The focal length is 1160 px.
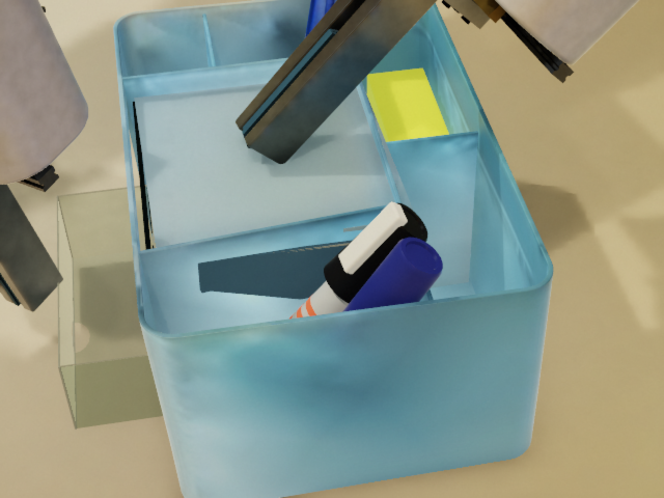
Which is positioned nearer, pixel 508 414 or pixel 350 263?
pixel 350 263

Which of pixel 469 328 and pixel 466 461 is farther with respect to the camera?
pixel 466 461

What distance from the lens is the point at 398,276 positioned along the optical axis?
0.386m

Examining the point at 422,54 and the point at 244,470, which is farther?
the point at 422,54

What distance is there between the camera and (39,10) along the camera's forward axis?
346 mm

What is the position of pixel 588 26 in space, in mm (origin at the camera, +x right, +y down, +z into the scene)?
(81, -70, 368)

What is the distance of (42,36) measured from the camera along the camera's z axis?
0.346m

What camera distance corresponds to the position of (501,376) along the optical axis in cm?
42.6

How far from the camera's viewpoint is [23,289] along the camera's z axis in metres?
0.464

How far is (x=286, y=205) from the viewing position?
43.6 cm

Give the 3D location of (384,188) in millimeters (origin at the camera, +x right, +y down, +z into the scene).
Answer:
(20, -23, 443)

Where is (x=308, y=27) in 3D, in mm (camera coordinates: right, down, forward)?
(-11, -100, 526)

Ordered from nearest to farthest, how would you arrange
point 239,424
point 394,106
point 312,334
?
point 312,334 → point 239,424 → point 394,106

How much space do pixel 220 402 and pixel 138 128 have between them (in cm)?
12.9

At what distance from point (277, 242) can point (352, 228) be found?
0.028 metres

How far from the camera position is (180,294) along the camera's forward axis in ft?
1.410

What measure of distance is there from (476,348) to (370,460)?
69mm

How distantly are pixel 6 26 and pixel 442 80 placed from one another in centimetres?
24.1

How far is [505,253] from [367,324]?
9.3 cm

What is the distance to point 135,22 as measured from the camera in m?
0.516

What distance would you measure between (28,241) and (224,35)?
0.451 ft

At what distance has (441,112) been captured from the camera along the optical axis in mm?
540

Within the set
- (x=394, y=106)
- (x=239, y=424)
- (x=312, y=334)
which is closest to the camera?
(x=312, y=334)
